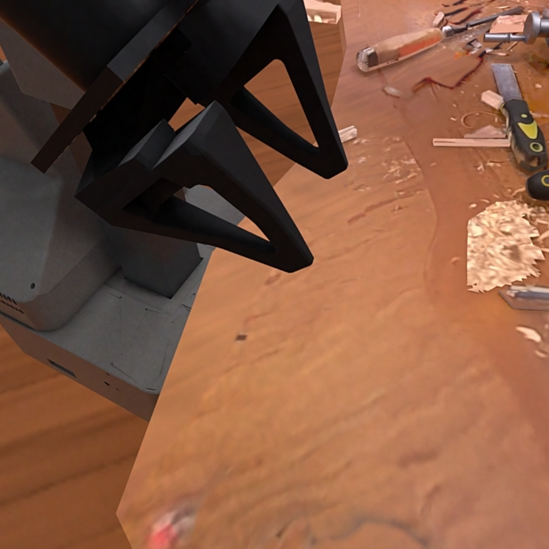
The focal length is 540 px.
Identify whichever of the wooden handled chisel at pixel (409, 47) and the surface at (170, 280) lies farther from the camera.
The surface at (170, 280) is the farther one.
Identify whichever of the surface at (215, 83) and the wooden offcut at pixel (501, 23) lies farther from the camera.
The wooden offcut at pixel (501, 23) is the farther one.
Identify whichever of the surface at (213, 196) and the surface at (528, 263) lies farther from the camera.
The surface at (213, 196) is the farther one.
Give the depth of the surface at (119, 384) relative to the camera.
Somewhere near 1027 millimeters.
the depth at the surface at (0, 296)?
That's 1023 millimeters.
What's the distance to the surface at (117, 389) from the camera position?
Roughly 1069 millimeters.
